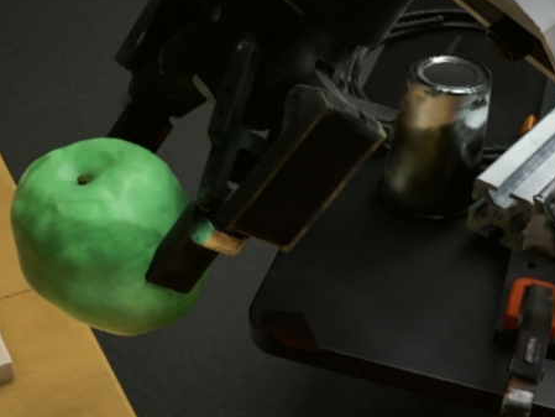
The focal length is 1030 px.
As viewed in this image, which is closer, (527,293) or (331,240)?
(527,293)

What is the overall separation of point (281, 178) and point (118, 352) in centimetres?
129.3

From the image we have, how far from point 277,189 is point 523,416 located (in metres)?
0.221

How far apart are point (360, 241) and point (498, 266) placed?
8.8 centimetres

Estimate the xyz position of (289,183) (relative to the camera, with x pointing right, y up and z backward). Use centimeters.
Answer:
(0.4, 0.9, -36.2)

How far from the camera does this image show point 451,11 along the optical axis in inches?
34.75

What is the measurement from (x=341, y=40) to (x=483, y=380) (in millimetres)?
257

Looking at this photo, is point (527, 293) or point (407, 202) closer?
point (527, 293)

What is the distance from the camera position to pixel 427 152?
64.6 centimetres

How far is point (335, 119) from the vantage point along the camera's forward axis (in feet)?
1.151

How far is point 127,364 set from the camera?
1586mm

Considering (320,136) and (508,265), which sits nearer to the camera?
(320,136)

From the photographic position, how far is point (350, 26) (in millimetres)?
374

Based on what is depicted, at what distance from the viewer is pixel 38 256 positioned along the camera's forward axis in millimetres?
400

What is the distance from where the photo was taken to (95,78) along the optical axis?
2.257 m

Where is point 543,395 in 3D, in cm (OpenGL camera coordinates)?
(14.4, -10.1, -55.3)

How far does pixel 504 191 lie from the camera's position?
2.075 ft
